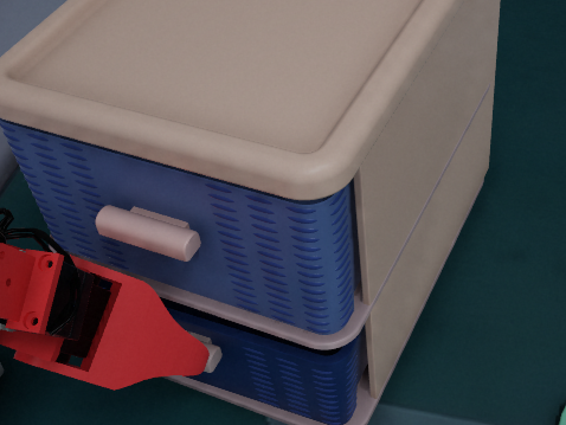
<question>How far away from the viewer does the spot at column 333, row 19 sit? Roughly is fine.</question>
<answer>31 centimetres.</answer>
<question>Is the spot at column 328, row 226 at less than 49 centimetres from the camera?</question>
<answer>Yes.</answer>
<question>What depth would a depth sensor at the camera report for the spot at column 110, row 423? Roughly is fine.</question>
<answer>38 centimetres.</answer>
